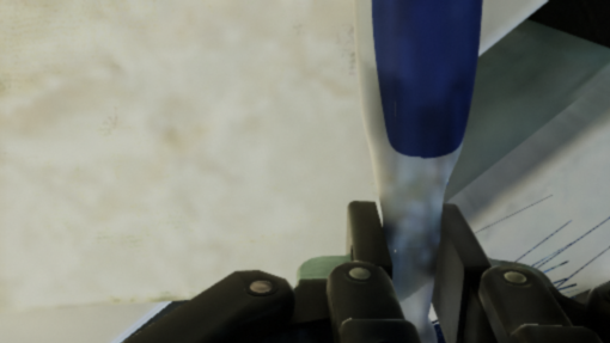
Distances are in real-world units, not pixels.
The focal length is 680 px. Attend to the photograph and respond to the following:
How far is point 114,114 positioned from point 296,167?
71 mm

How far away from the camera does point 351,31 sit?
9.37 inches

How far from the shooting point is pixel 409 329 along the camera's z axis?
100 millimetres

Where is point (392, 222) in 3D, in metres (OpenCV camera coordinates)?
(0.020, 0.012, 0.153)

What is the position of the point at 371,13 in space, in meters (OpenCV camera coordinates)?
(0.013, -0.031, 0.133)

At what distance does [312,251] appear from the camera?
26.9 cm

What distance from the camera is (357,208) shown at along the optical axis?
160mm

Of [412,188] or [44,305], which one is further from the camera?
[44,305]

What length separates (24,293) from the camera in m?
0.273

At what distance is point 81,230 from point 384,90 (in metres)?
0.169

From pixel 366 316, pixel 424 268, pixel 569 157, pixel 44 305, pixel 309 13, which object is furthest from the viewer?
pixel 569 157

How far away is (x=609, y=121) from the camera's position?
1.135 feet

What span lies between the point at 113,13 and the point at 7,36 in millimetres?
39

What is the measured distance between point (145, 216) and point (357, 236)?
5.37 inches

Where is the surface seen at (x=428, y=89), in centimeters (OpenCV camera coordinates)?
(2.5, -1.7, 13.5)

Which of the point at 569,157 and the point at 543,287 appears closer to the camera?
the point at 543,287

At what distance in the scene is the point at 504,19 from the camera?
24.2cm

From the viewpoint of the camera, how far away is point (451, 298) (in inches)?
5.68

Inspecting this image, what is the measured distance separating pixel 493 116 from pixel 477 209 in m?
0.107

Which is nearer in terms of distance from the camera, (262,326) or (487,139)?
(262,326)

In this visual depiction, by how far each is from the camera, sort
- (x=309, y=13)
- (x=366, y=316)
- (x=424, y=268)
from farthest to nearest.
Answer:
(x=309, y=13)
(x=424, y=268)
(x=366, y=316)

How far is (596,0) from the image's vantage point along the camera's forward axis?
4.053 ft

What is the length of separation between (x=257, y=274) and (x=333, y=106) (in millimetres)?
133
